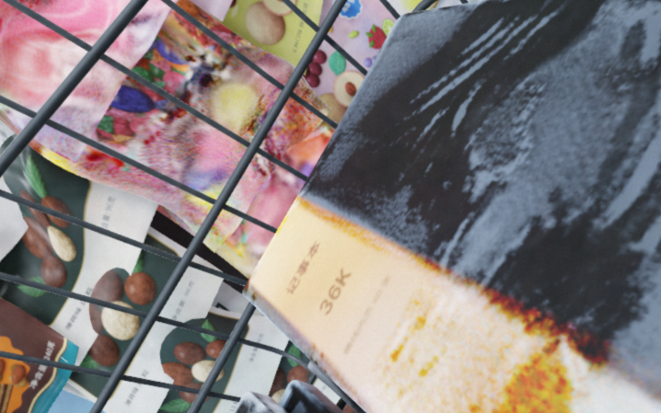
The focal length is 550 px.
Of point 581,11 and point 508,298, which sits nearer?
point 508,298

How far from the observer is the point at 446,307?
0.441ft

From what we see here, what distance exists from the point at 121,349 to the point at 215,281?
0.079m

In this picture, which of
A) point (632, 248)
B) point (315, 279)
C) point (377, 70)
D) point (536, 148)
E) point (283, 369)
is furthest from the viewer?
point (283, 369)

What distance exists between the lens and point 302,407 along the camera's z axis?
20.9 cm

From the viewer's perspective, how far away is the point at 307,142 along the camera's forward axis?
39.8 cm

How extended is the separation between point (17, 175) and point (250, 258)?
0.148m

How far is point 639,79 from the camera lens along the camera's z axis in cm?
12.4

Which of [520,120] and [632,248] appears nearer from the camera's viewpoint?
[632,248]

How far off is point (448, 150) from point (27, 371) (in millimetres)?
326

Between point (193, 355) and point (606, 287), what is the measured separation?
320 mm

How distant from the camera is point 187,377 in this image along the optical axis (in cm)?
38.1

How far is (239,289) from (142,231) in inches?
7.24

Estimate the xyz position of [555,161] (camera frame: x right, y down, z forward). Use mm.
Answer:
(52, -10, 131)

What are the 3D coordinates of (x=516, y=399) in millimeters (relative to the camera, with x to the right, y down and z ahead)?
(38, 40, 110)

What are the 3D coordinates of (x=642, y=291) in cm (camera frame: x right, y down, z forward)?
(5.7, 1.6, 10.3)

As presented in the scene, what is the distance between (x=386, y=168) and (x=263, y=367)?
0.947 feet

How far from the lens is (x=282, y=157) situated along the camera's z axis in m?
0.387

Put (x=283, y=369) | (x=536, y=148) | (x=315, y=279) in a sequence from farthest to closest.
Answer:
(x=283, y=369), (x=315, y=279), (x=536, y=148)

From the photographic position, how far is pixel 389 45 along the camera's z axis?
0.215 m

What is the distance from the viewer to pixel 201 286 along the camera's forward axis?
38.6 centimetres

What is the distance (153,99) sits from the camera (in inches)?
13.41
